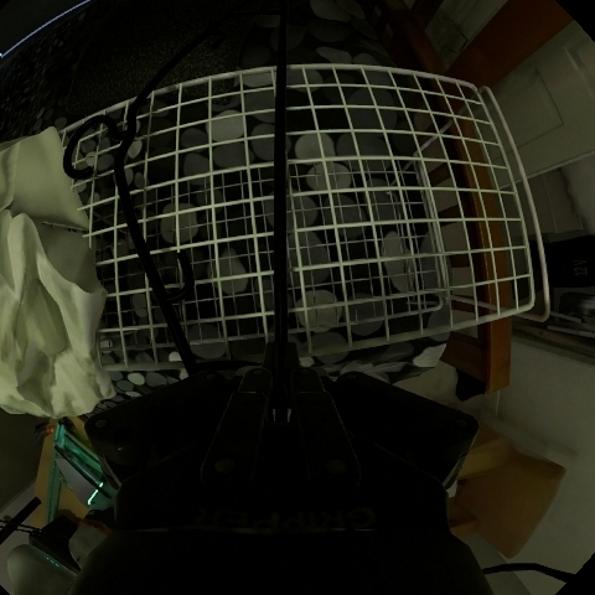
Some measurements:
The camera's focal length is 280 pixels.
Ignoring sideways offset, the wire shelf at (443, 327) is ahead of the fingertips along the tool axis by 25 millimeters.
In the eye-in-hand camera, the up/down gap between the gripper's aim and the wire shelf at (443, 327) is 8 millimeters up.
